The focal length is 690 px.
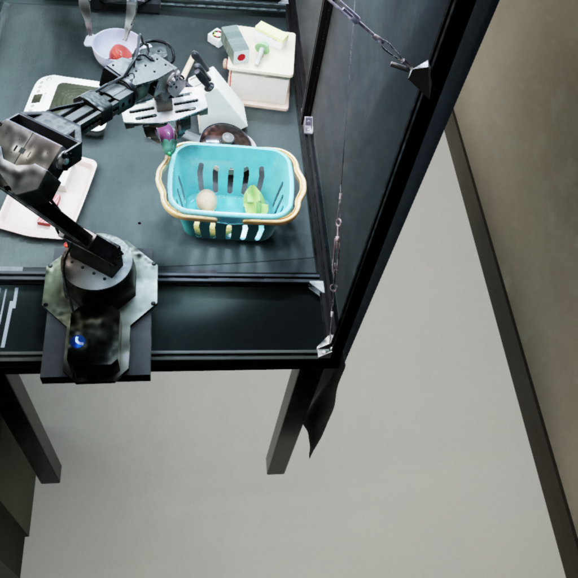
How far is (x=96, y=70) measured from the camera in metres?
1.651

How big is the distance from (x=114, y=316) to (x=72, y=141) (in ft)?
1.240

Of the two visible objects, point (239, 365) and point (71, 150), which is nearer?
point (71, 150)

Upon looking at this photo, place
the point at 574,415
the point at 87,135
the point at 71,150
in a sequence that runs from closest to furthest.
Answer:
the point at 71,150, the point at 87,135, the point at 574,415

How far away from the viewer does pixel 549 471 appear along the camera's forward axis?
6.526 ft

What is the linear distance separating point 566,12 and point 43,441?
177.9 cm

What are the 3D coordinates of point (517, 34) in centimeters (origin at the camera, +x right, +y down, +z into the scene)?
(72.4, -80.8, 220.1)

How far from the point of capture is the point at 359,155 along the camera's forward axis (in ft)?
3.801

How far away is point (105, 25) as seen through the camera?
1.742 metres

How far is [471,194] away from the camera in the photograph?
8.316 feet

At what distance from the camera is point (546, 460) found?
6.577 feet

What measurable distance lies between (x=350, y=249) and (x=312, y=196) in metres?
0.316

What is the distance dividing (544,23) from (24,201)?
171.0 centimetres

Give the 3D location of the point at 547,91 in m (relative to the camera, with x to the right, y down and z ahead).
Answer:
(0.751, -0.574, 2.016)

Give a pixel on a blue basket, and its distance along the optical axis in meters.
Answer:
(277, 163), 1.427 meters

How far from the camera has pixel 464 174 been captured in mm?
2596

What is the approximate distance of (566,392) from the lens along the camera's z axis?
6.295 ft

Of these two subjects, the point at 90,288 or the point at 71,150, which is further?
the point at 90,288
